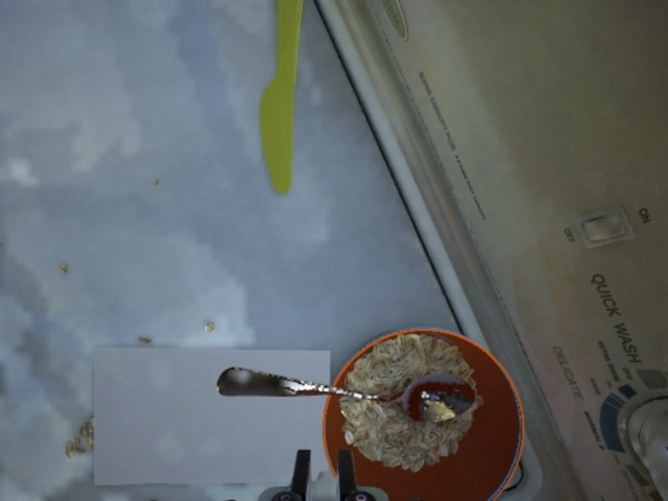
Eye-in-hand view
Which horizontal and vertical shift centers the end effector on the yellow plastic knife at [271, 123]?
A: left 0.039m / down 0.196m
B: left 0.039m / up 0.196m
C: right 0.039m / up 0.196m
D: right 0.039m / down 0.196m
B
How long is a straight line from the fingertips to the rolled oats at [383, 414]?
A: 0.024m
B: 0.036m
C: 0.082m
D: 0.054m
C
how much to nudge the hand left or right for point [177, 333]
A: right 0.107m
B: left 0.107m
B
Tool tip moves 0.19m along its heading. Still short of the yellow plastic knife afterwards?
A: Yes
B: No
B
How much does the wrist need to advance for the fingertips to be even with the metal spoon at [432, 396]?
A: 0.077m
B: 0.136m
A
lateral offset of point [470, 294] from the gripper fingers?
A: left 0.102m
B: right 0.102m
B
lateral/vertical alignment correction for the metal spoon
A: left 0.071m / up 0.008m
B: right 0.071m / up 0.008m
B
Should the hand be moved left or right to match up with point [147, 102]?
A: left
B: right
A
